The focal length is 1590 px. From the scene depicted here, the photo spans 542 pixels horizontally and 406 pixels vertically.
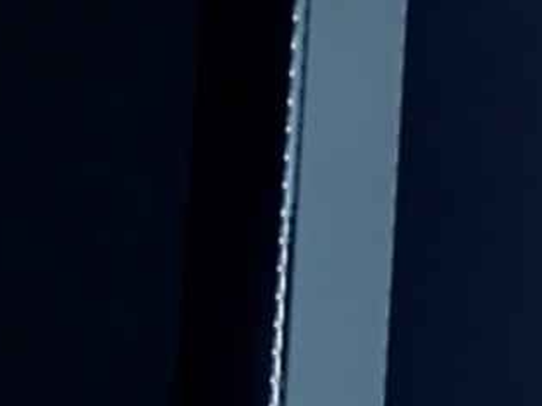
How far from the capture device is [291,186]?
0.125 meters

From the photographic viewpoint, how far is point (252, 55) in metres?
0.128

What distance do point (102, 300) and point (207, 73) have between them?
52 mm

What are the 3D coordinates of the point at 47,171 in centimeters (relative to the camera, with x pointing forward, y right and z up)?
(17.1, -2.4, 0.3)

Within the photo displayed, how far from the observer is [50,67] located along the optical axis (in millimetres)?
171

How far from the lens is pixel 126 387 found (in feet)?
0.591

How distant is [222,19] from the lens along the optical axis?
13.1 cm

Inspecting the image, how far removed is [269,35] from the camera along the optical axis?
0.127 metres

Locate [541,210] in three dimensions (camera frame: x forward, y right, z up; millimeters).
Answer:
(246, 41, -1)

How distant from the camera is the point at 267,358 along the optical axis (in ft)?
0.409

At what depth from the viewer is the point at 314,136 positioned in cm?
12.6

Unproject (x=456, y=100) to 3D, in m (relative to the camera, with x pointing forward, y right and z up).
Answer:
(0.229, 0.027, 0.015)

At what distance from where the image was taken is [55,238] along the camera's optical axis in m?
0.172
